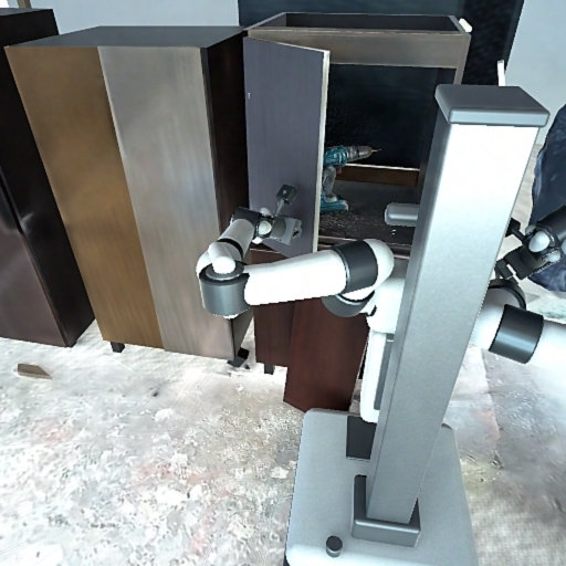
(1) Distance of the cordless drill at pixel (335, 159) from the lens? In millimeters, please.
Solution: It's about 1391 millimeters away.
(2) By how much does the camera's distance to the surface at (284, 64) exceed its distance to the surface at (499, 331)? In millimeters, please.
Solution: My estimate is 300 millimeters.
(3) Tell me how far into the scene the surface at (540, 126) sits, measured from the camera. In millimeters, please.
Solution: It's about 504 millimeters away.
